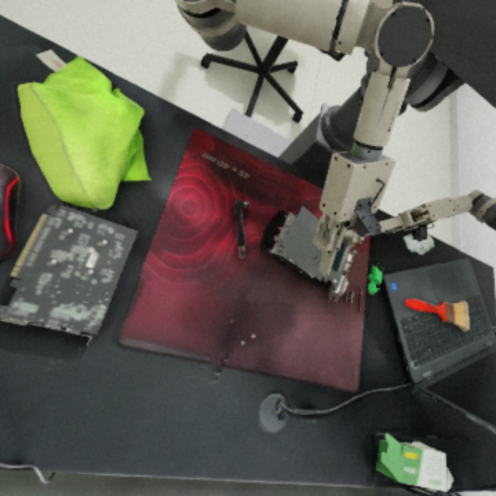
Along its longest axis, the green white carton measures 6 inches.
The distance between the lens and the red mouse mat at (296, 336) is 23 inches.
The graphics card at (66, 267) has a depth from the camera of 16 inches.
